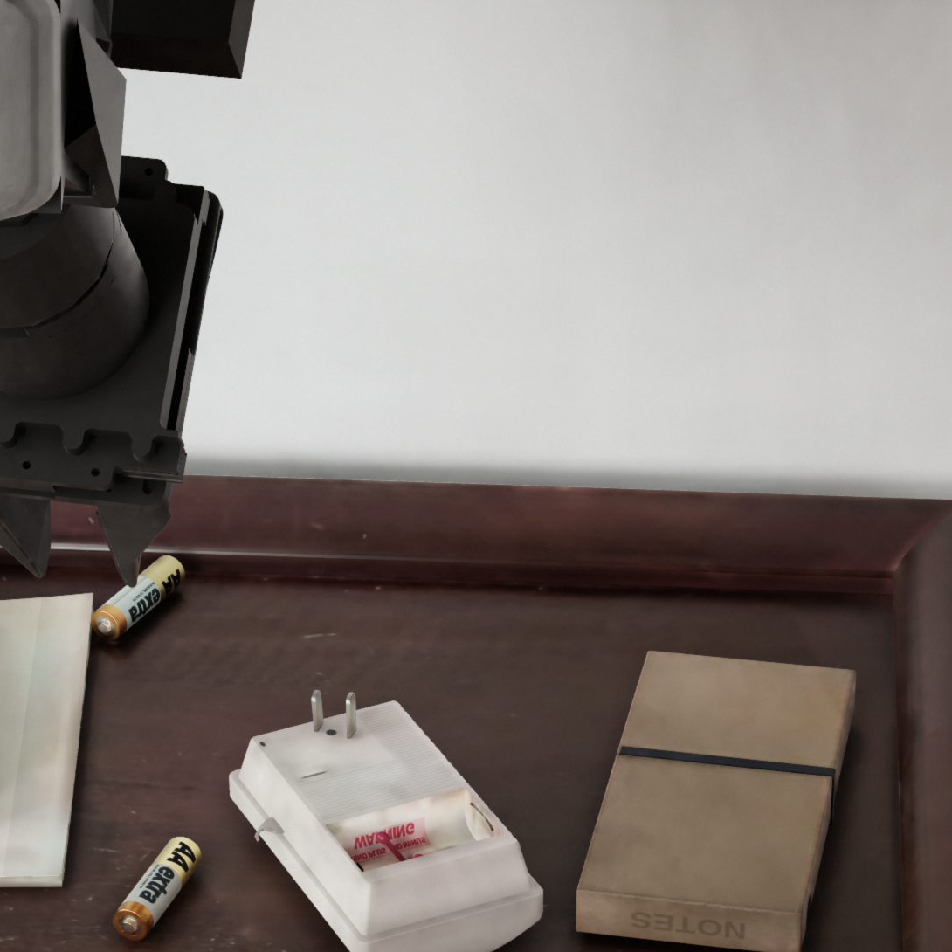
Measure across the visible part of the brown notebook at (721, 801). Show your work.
Real size ≈ 8.3 cm
Edges: (608, 780), (832, 823)
Size in the image = √((832 - 608)² + (823 - 780)²) = 228 px
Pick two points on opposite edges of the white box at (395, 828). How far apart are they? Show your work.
Real size ≈ 7.2 cm
Edges: (310, 900), (460, 775)
Size in the image = √((460 - 310)² + (900 - 775)²) = 195 px
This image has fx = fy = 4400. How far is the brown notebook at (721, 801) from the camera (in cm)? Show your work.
Depth = focal length × real size / size in the image = 4400 × 8.3 / 228 = 160.2 cm
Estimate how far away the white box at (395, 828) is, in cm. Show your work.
Depth = focal length × real size / size in the image = 4400 × 7.2 / 195 = 162.5 cm
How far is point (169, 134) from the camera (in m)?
1.759
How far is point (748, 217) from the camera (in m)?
1.754
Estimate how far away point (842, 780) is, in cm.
165.0
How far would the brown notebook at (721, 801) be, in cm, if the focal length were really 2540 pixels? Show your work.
Depth = focal length × real size / size in the image = 2540 × 8.3 / 228 = 92.5 cm
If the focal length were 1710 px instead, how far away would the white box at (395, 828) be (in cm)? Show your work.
Depth = focal length × real size / size in the image = 1710 × 7.2 / 195 = 63.1 cm
